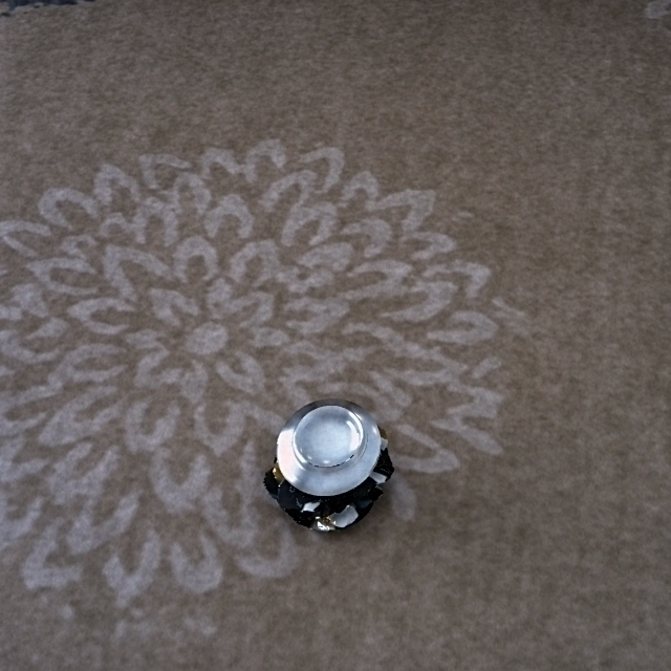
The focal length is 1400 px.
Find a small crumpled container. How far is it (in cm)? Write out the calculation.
Pixel: (348, 460)
Edges: (283, 510), (374, 420)
Span in pixels = sqrt((374 - 283)^2 + (510 - 420)^2) = 128 px
True span ≈ 7.6 cm
Distance from the camera = focal length * true span / span in pixels = 1400 * 7.6 / 128 = 83.1 cm
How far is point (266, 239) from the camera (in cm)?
102.7
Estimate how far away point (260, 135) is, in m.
1.113
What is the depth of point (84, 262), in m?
1.013
